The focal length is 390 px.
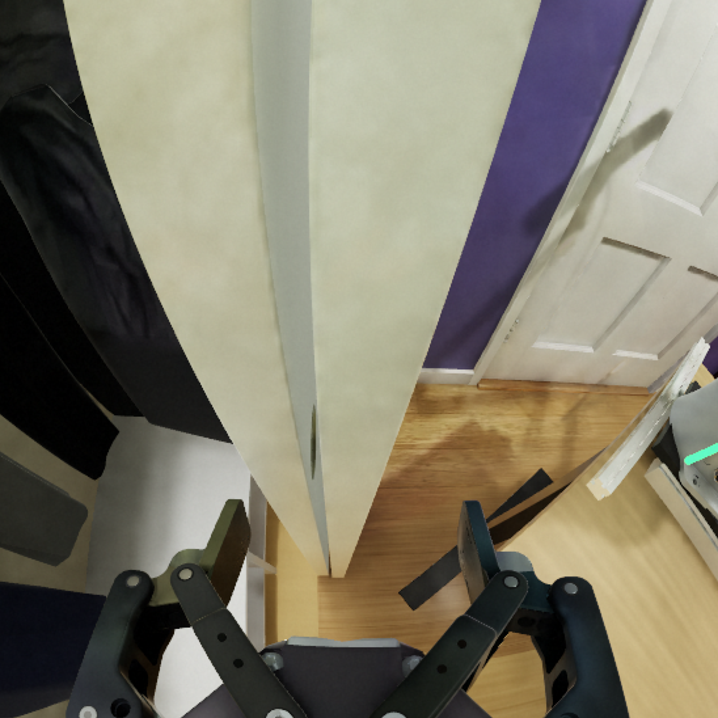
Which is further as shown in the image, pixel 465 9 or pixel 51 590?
pixel 51 590

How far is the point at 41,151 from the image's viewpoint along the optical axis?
21.8cm

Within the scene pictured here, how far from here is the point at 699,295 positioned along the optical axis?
101.8 centimetres

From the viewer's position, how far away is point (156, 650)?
90mm

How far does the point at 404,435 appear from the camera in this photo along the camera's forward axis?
1.323 m

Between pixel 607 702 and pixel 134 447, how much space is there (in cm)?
94.7

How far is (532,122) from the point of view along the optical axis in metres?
0.653

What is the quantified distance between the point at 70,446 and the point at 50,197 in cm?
48.5

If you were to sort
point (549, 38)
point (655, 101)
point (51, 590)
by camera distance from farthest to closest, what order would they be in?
point (655, 101) → point (549, 38) → point (51, 590)

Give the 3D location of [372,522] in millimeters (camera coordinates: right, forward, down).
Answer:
(41, 1143, 505)

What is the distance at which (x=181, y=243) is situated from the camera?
8.8cm

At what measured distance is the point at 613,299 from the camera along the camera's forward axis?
108.7 centimetres

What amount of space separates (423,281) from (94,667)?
5.29 inches

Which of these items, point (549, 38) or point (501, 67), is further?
point (549, 38)

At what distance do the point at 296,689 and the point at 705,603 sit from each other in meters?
0.564

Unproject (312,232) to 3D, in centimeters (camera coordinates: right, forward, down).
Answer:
(-1.0, 8.4, -2.8)

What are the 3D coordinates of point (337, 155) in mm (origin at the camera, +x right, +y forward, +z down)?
(-4, 68, -39)

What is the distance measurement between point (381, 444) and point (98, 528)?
83.0 cm

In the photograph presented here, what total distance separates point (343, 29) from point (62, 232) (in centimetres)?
37.0

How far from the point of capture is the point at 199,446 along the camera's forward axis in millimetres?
806

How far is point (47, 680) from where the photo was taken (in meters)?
0.236

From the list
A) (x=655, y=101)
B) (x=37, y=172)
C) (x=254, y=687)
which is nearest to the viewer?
(x=254, y=687)

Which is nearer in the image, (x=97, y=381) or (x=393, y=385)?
(x=393, y=385)
